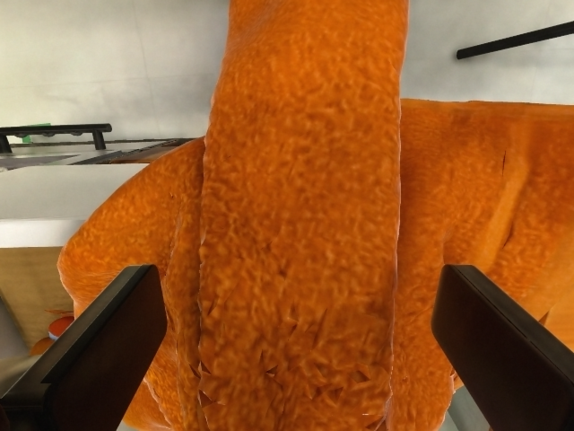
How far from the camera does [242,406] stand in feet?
0.24

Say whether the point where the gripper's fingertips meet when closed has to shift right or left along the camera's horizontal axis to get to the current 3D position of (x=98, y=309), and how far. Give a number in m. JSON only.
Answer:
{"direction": "left", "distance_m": 0.040}

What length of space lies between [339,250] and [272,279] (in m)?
0.02

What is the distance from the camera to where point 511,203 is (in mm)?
119

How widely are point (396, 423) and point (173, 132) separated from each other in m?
0.67

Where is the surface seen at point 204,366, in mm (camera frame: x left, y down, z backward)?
(20, 37, -73)

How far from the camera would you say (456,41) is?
599 millimetres

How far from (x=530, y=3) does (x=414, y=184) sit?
74.0 cm

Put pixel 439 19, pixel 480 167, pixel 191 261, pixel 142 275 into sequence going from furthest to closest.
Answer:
pixel 439 19 → pixel 480 167 → pixel 191 261 → pixel 142 275

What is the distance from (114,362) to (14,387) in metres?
0.02

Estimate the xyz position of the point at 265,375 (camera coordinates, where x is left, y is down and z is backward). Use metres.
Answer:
(0.005, 0.041, -0.076)

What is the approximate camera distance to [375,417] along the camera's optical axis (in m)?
0.08

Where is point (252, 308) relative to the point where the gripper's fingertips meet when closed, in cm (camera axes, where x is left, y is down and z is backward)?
(1.2, 0.6, 1.1)

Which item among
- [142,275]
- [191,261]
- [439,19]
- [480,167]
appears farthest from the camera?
[439,19]

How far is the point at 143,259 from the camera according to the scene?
112 mm

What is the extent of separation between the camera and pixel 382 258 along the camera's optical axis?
0.08 meters

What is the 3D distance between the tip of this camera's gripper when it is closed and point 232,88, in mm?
63

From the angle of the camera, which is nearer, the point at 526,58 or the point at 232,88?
the point at 232,88

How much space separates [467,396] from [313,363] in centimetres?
17.2

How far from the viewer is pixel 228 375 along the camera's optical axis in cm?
7.3

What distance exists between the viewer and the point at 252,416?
0.07 metres

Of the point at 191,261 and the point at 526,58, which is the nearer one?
the point at 191,261

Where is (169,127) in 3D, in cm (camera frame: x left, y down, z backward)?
(25.5, -19.0, -65.0)

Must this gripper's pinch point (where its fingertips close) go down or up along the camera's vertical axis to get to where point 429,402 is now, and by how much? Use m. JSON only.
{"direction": "down", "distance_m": 0.050}

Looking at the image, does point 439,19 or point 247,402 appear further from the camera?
point 439,19

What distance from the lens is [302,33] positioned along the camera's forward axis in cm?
8.8

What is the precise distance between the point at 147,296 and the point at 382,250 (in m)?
0.06
